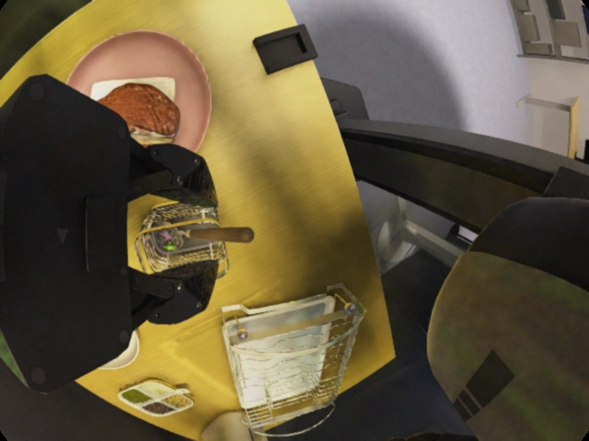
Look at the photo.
Question: Estimate the distance that separates the point at <156, 117> and the dish rack at pixel <352, 309>. Tell me briefly.
Answer: Somewhere around 0.431 metres.

Question: Estimate the distance that separates the point at <224, 287> and the silver wire utensil basket at pixel <182, 220>. Tell me briefly.
Answer: Somewhere around 0.144 metres.

Question: Estimate the distance that separates the white divided tray at pixel <144, 381> and the wooden-handled utensil at pixel <234, 235>. Tell me briefly.
Answer: Somewhere around 0.477 metres.

Question: Estimate the distance that separates the point at <403, 154> and the point at <370, 322>. Tell me briefly.
Answer: Somewhere around 0.438 metres.

Question: Estimate the distance that separates the point at <259, 299> and the point at <97, 388>. Tell me briefly.
Answer: Somewhere around 0.510 metres.

Question: Estimate the camera's range to the white divided tray at pixel <144, 381>. Answer in a sentence.
Answer: I'd say 0.401 metres.

Question: Could you check which is nearer to the camera, the silver wire utensil basket at pixel <182, 220> or the dish rack at pixel <352, 309>? Answer in a sentence.
Answer: The silver wire utensil basket is in front.

